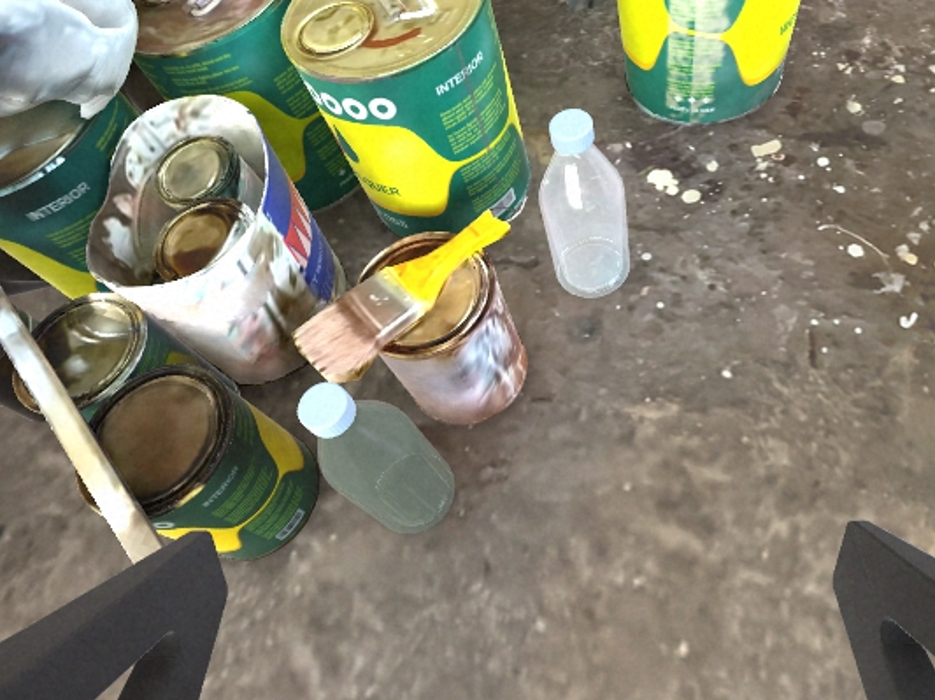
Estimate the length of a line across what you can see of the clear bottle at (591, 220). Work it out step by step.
Real size: about 6.6 cm
Edge pixels: (545, 230), (626, 214)
Size in the image = sqrt((626 - 545)^2 + (230 - 214)^2) = 83 px
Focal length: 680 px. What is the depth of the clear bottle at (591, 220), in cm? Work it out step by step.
Depth = focal length * real size / size in the image = 680 * 6.6 / 83 = 54.1 cm
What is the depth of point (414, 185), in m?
0.598
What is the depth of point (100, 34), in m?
0.445
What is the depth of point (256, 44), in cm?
56.5
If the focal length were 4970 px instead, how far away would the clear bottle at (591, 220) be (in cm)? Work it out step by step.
Depth = focal length * real size / size in the image = 4970 * 6.6 / 83 = 395.2 cm
